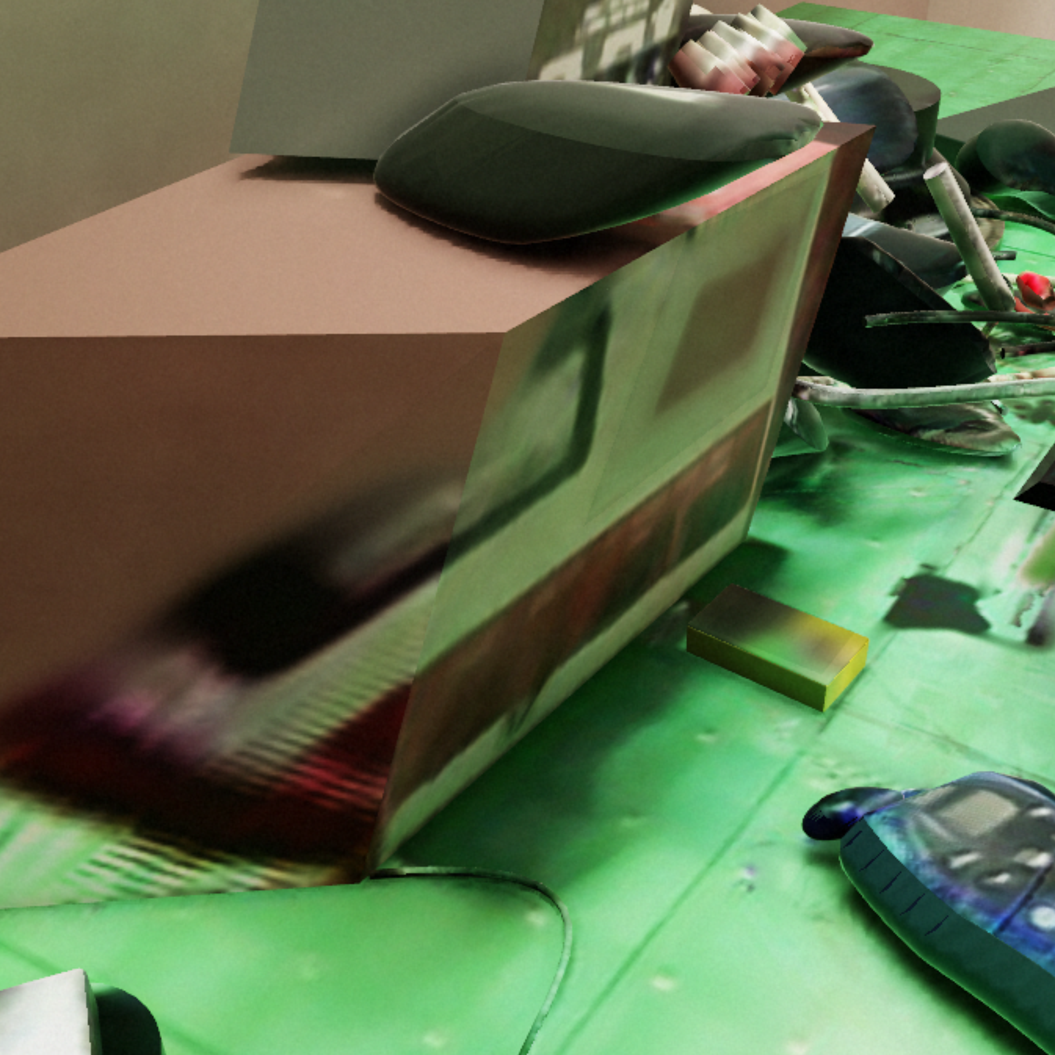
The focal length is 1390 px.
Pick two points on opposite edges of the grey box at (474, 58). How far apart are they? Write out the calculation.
True span: about 18.5 cm
Endpoints: (249, 47), (819, 77)
Span in pixels = sqrt((819 - 249)^2 + (77 - 47)^2) = 571 px
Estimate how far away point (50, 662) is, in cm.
34.7
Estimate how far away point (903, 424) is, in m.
0.593
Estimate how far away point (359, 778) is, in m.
0.373
